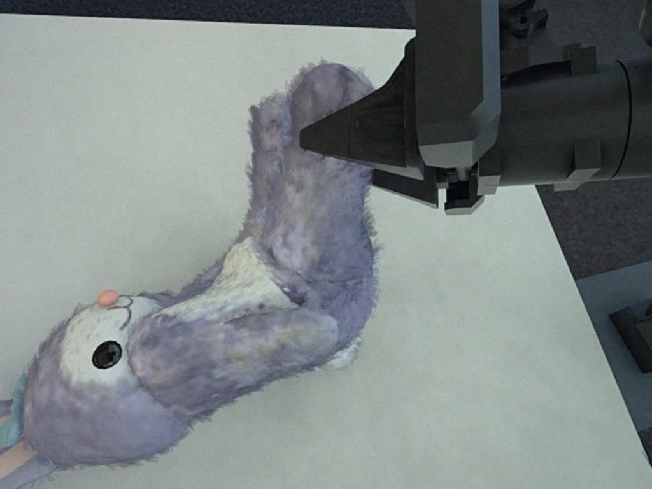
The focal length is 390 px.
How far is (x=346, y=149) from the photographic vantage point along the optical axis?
202 millimetres

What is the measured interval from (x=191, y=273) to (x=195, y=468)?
0.512ft

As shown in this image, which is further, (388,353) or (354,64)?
(354,64)

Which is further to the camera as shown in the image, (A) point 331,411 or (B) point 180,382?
(A) point 331,411

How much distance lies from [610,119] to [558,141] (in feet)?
0.070

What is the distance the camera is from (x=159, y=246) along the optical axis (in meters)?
0.361

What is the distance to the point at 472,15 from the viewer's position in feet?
0.429

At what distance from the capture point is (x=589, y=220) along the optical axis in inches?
54.93

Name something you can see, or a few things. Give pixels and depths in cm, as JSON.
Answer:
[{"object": "purple rabbit doll", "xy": [297, 219], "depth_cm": 22.1}]

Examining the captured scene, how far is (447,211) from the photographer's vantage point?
28.2 centimetres

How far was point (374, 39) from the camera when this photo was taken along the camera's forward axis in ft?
1.738

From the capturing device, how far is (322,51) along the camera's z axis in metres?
0.506

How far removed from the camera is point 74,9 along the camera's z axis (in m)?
1.548

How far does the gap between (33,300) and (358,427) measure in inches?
11.38

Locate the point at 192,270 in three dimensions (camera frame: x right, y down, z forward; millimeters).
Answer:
(-121, 23, 355)

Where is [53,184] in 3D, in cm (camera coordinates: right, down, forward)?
(-26.3, -5.7, 37.5)

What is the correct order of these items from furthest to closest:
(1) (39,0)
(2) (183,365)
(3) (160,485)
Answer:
(1) (39,0) > (3) (160,485) > (2) (183,365)

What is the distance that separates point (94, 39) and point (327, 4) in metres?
1.565
